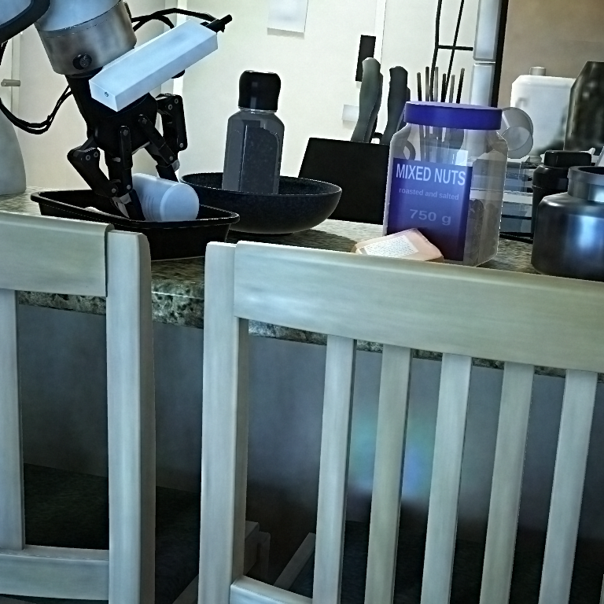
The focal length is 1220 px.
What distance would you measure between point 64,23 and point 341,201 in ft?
1.94

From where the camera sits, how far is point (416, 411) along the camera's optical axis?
1.52m

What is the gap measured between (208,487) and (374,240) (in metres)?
0.37

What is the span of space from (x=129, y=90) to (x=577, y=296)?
480 mm

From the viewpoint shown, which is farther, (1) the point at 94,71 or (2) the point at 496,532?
(1) the point at 94,71

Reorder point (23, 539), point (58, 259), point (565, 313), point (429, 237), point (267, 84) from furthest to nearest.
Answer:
1. point (267, 84)
2. point (429, 237)
3. point (23, 539)
4. point (58, 259)
5. point (565, 313)

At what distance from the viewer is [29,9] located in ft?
3.65

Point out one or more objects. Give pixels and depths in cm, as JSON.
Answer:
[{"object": "knife", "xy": [367, 88], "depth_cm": 172.1}, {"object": "wooden chair", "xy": [462, 322], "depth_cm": 88.9}, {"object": "translucent bottle", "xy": [258, 162], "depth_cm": 140.3}]

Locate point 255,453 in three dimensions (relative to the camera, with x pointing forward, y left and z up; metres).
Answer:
(1.588, 0.060, -0.198)

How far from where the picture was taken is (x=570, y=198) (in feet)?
4.21

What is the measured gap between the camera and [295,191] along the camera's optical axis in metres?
1.51

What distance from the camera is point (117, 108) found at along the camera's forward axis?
112.2 cm

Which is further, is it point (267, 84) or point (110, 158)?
point (267, 84)

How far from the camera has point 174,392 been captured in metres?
1.60

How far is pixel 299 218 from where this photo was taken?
4.494ft

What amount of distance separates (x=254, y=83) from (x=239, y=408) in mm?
507

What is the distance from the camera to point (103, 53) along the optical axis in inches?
45.92

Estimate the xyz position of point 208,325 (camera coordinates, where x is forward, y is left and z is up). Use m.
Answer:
(0.980, 0.076, -0.019)
